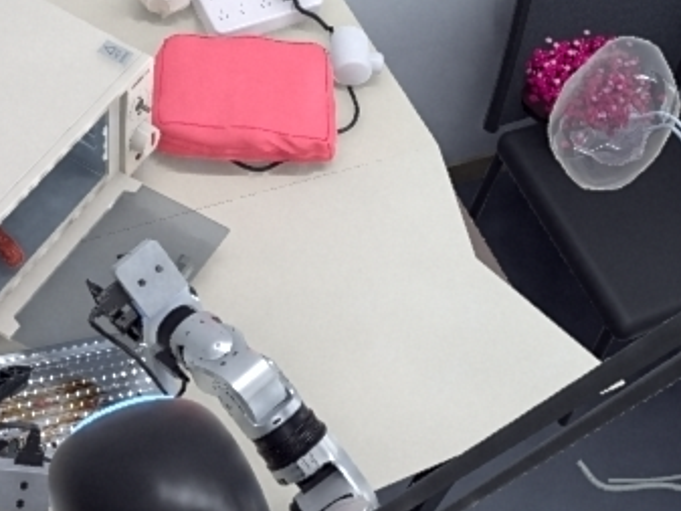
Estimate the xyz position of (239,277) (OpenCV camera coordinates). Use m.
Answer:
(-0.114, 0.026, 1.244)

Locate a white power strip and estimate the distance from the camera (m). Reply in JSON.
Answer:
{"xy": [259, 3], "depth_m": 1.448}

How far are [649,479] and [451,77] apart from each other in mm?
860

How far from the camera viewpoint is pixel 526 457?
345mm

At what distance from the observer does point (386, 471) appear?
114.3cm

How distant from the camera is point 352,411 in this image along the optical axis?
1.175 m

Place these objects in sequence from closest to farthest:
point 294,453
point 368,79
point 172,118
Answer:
point 294,453, point 172,118, point 368,79

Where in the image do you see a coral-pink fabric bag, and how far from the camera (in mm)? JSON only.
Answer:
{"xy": [251, 73], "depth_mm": 1312}

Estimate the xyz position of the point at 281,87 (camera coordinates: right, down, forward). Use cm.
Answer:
(-6.9, -20.0, 131.0)

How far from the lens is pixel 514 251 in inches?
90.73

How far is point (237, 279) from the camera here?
1242 mm

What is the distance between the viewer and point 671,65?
2.084 meters

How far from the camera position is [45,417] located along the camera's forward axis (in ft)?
3.633

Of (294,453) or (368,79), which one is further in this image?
(368,79)

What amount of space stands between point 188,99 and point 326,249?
234 millimetres

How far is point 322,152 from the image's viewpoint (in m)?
1.319

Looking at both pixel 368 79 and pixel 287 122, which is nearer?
pixel 287 122

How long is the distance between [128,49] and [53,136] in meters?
0.139

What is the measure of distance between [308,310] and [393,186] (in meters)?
0.216
